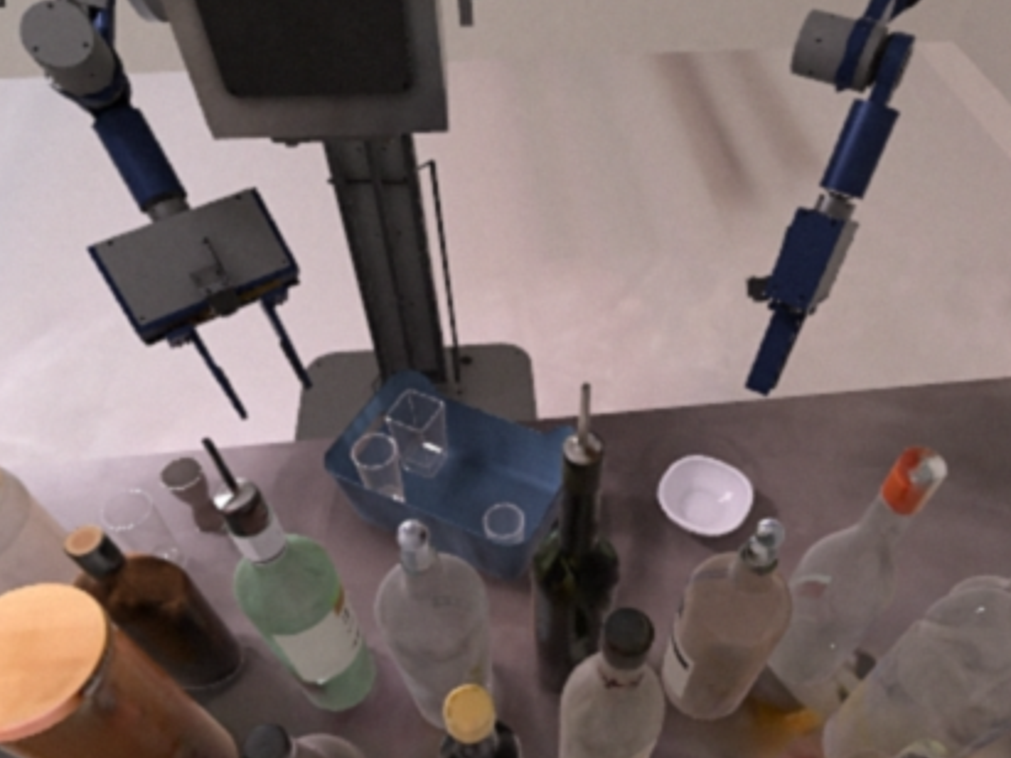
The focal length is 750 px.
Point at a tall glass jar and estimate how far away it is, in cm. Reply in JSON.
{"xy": [158, 742], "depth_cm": 55.2}
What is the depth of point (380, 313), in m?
1.50
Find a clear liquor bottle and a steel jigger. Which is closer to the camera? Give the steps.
Clear liquor bottle: at (441, 604), depth ≈ 54.8 cm
Steel jigger: at (193, 490), depth ≈ 77.6 cm
Compare the depths: 54.8 < 77.6
Closer: clear liquor bottle
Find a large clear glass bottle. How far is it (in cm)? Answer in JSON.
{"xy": [933, 675], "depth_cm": 51.2}
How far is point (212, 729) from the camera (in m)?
0.64
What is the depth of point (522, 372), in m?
1.72
